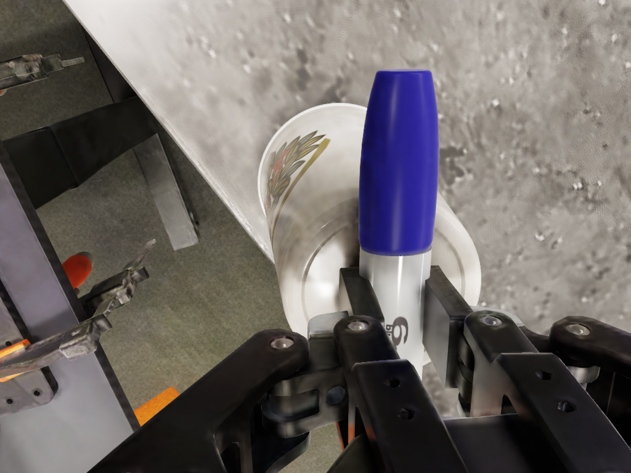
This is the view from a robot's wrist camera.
The scene depth at the spot at pixel <129, 408> is 507mm.
Checking the spot at pixel <445, 398> against the spot at pixel <89, 409>, the farther from the camera turns out to be the spot at pixel <89, 409>.
The range from the camera to the spot at pixel <257, 430> is 128mm.
